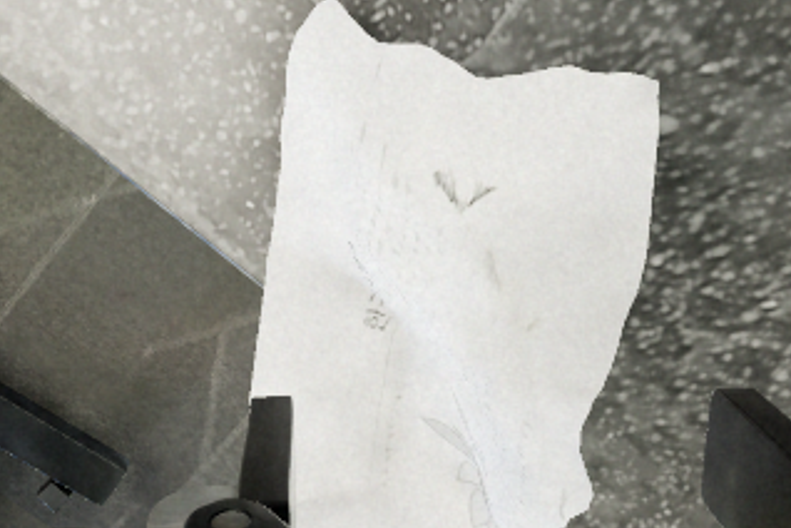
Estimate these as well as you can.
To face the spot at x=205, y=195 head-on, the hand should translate 5.7cm to the left and 2.6cm up.
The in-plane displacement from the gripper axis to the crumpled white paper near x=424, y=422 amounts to 0.2cm to the left and 3.5cm down.
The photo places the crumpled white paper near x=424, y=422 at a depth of 25.6cm.
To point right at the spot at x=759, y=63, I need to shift 7.6cm to the right and 5.7cm up.
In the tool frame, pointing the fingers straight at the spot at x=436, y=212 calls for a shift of 0.8cm to the left and 3.3cm up.
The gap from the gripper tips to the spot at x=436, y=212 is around 4.2cm.
